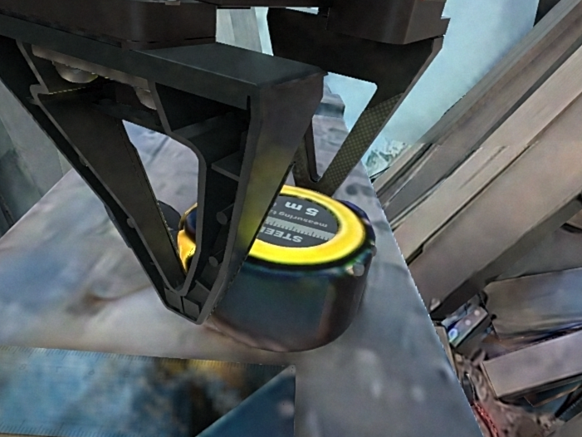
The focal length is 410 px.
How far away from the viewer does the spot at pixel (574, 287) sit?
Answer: Approx. 34.2 inches.
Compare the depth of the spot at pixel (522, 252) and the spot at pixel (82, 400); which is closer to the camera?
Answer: The spot at pixel (82, 400).
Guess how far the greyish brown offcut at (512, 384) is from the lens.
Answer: Approx. 33.3 inches.
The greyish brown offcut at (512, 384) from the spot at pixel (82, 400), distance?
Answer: Approx. 37.7 inches.
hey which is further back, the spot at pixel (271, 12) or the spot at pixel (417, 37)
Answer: The spot at pixel (271, 12).
